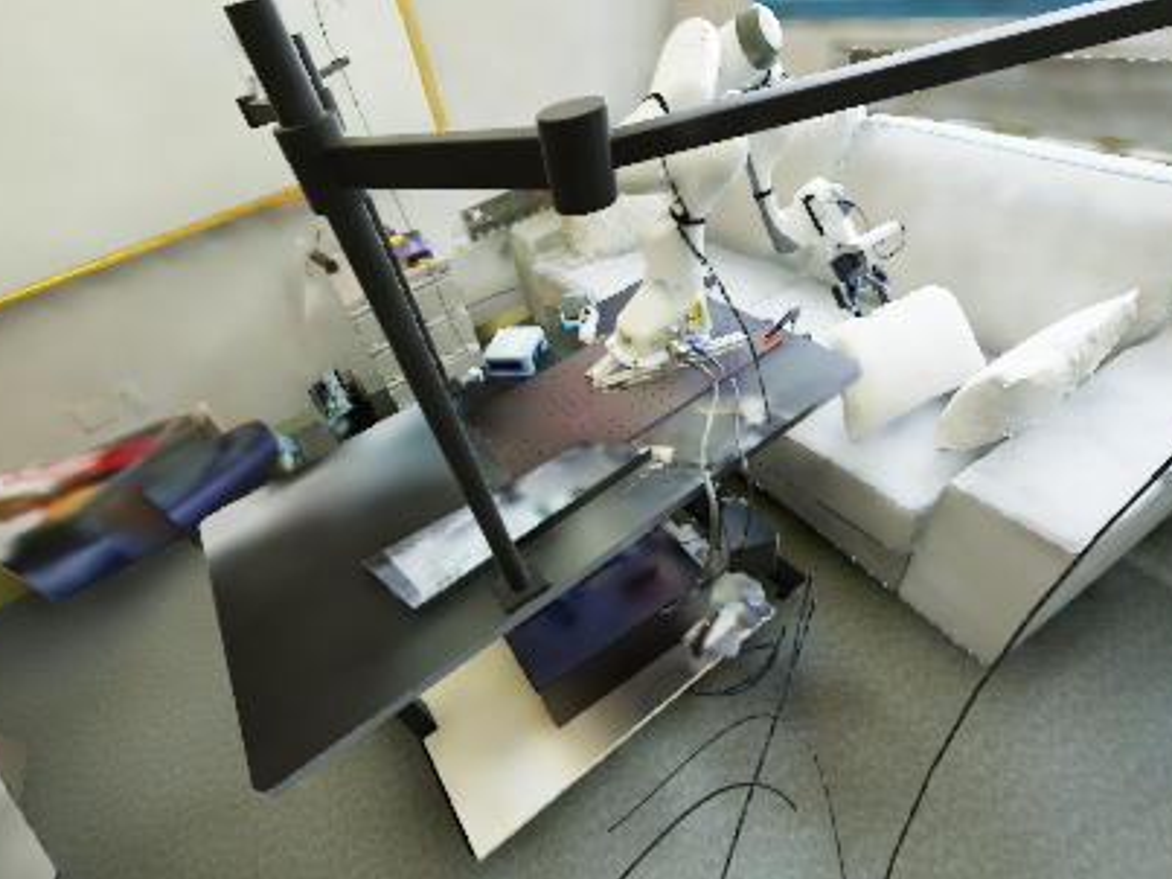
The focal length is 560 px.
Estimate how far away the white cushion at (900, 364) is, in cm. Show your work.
True size ≈ 24.5 cm
Opposite edges: (875, 309), (919, 404)
Size in pixels = √((919 − 875)² + (404 − 309)²) = 105 px
Depth = focal length × true size / size in pixels = 560 × 24.5 / 105 = 130.7 cm
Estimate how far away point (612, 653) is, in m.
1.231
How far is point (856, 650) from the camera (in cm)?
140.7
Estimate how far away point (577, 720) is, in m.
1.315
